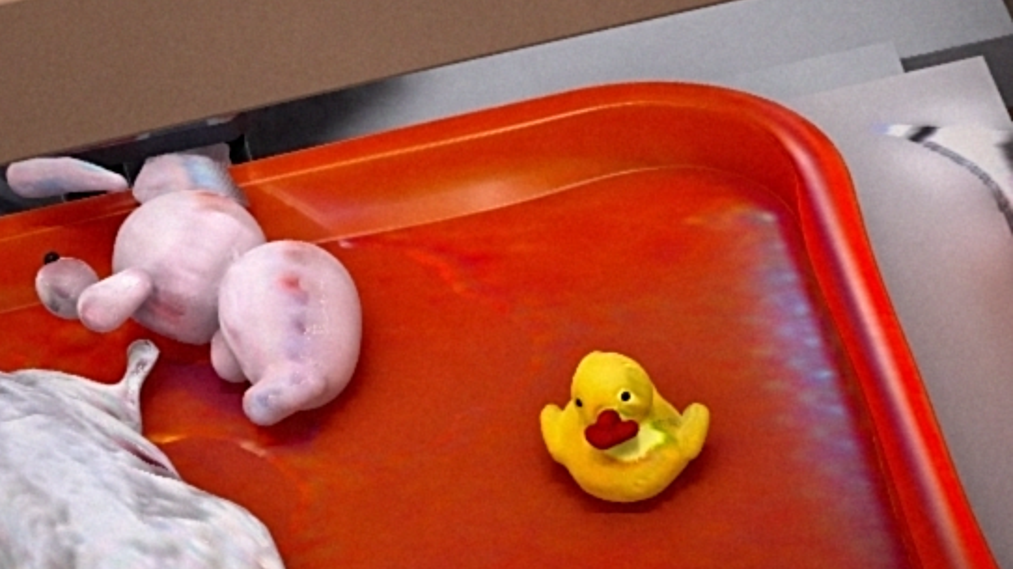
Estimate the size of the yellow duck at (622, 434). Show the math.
True size ≈ 2.8 cm
Edge pixels: (570, 401), (680, 471)
Apparent size = sqrt((680 - 570)^2 + (471 - 401)^2) = 130 px
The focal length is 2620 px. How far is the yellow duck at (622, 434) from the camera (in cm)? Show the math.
Distance = focal length * true size / apparent size = 2620 * 2.8 / 130 = 56.4 cm
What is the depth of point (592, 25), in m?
0.264
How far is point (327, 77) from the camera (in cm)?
26.5
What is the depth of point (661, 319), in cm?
60.1
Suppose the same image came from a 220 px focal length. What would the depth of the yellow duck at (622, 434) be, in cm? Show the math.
Distance = focal length * true size / apparent size = 220 * 2.8 / 130 = 4.7 cm
